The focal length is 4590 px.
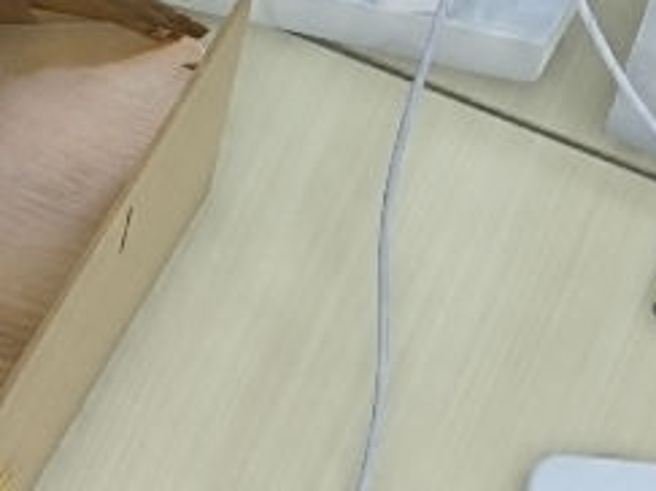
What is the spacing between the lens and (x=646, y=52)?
1.662 metres

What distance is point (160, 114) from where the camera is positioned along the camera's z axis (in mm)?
1613

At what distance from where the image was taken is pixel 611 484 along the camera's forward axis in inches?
64.21

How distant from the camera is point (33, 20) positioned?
1.675 metres

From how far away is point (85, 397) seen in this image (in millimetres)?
1623

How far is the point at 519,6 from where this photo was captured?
1702mm

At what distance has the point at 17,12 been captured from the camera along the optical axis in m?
1.675
